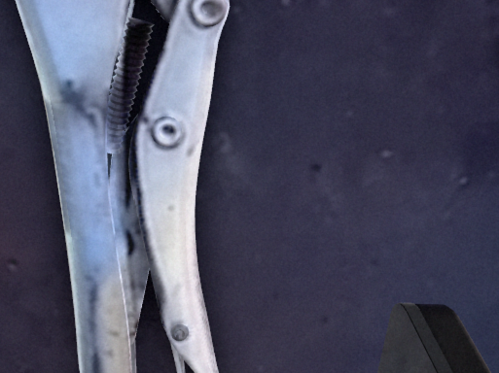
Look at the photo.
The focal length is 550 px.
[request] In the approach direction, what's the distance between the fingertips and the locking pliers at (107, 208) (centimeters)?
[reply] 5.7 centimeters.
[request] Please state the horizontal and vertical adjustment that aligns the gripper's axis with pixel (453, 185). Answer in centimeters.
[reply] Right 7.9 centimeters; down 1.8 centimeters.
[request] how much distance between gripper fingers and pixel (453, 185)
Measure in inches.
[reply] 4.3 inches.
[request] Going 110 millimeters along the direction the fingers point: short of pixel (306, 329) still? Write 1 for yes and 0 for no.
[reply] 0
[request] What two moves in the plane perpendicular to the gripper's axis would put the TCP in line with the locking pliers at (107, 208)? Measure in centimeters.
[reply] Left 1.6 centimeters; down 1.6 centimeters.
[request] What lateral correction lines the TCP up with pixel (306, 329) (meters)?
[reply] Right 0.040 meters.
